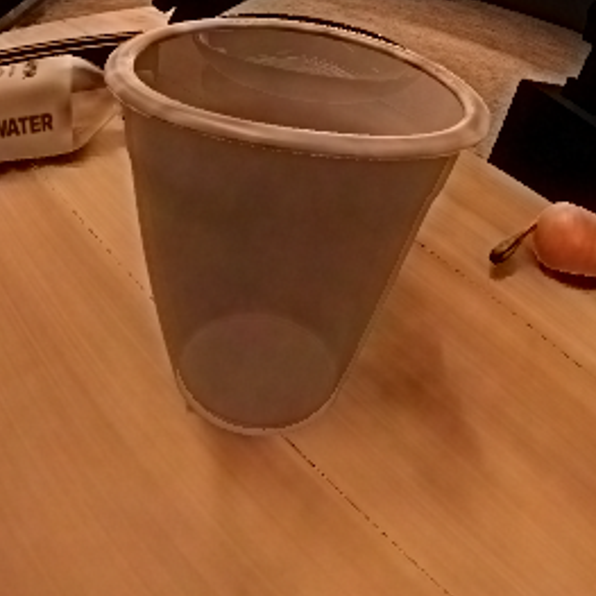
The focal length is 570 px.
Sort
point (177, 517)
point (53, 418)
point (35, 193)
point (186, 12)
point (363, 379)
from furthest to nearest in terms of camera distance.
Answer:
point (35, 193)
point (186, 12)
point (363, 379)
point (53, 418)
point (177, 517)

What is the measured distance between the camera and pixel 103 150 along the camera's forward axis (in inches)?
14.00

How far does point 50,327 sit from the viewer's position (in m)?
0.23

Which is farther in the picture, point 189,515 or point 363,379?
point 363,379

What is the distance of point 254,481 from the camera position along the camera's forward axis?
0.19m

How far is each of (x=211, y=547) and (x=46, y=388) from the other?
0.305ft

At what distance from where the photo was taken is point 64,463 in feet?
0.61

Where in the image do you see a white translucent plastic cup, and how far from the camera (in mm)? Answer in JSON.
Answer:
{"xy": [254, 180], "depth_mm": 120}

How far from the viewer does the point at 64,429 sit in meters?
0.20

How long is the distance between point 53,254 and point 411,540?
0.698ft

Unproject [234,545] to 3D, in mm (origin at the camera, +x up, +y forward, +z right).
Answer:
(-77, 170, -22)

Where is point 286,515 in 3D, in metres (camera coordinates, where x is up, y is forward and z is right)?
(-0.071, 0.181, -0.005)

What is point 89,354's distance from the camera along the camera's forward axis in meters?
0.22

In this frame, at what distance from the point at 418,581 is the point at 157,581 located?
84 mm

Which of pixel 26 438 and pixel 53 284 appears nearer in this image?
pixel 26 438

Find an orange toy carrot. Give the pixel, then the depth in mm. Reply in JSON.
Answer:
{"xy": [581, 250], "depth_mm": 298}

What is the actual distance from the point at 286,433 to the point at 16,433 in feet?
0.34

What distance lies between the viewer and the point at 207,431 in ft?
0.67

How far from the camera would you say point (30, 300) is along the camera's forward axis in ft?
0.80
